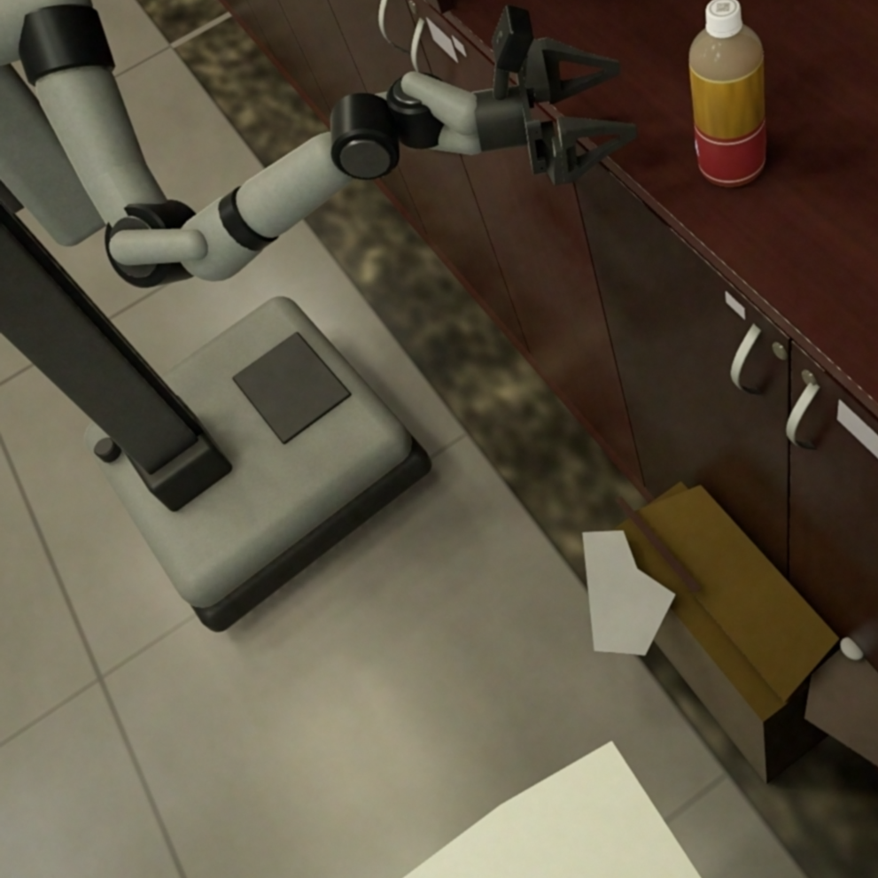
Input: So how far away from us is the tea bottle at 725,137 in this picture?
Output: 985mm
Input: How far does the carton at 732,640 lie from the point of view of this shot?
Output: 1407mm
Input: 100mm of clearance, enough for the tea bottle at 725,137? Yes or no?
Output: yes
